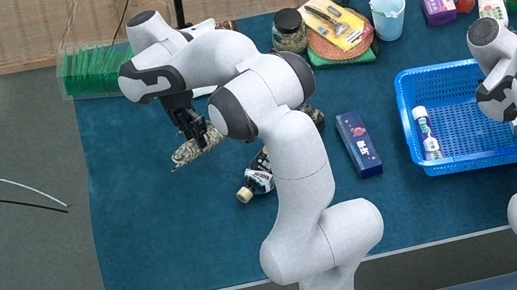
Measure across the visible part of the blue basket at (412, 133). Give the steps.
True size ≈ 25.4 cm
Edge pixels: (464, 59), (482, 168)
Size in pixels = √((482 - 464)² + (168 - 59)²) = 110 px
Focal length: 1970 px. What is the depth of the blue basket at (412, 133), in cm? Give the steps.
Depth = focal length × true size / size in pixels = 1970 × 25.4 / 110 = 454.9 cm
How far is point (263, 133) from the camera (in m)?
3.716
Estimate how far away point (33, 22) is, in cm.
539.6
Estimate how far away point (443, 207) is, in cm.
430.9
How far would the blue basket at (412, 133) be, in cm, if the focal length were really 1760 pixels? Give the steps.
Depth = focal length × true size / size in pixels = 1760 × 25.4 / 110 = 406.4 cm
